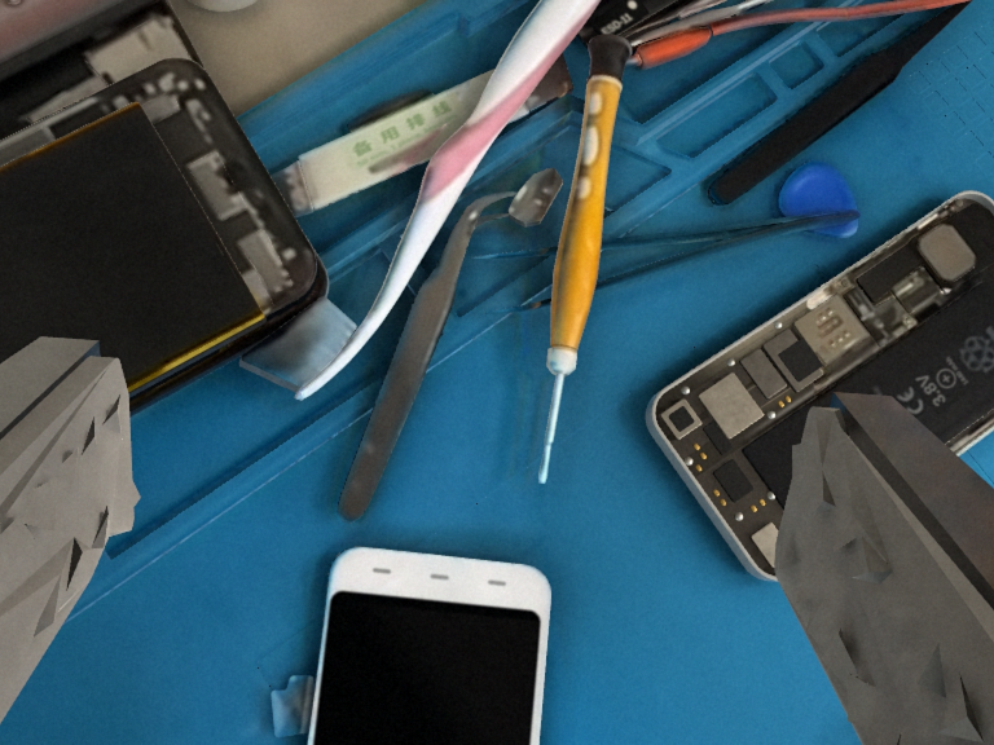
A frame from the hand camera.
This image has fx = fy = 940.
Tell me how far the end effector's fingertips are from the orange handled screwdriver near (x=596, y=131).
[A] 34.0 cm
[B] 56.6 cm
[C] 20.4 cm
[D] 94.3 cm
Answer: C
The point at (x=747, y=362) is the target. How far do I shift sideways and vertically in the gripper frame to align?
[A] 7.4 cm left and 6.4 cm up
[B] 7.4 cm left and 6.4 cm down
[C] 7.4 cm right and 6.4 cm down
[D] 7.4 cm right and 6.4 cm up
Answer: C
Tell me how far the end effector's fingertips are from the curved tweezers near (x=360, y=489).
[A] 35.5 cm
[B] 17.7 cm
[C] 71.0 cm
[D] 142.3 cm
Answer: B
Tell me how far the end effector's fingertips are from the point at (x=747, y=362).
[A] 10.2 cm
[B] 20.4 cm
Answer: B
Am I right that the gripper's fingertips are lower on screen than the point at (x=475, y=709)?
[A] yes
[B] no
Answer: B
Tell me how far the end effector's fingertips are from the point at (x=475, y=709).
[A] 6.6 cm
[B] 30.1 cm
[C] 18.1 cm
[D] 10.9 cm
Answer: C
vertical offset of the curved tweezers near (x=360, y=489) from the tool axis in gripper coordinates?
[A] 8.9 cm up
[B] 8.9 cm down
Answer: B
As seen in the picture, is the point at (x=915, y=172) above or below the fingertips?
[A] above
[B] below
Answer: A
